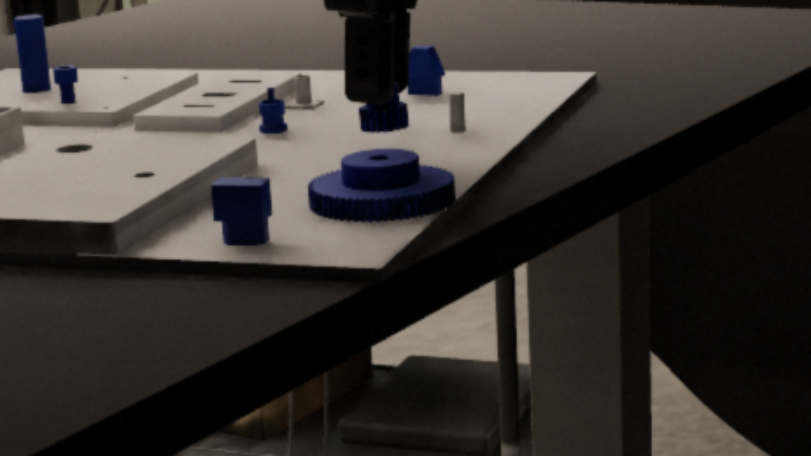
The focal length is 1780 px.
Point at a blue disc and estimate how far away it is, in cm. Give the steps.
Location: (335, 193)
Edges: (308, 185), (454, 185)
Size in the image = 454 - 308 = 146 px
Physical size ≈ 6.3 cm
Depth = focal length · physical size / size in the image = 1780 · 6.3 / 146 = 76.8 cm
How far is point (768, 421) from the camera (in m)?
2.284
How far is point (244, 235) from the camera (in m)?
0.714
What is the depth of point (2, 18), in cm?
235.7
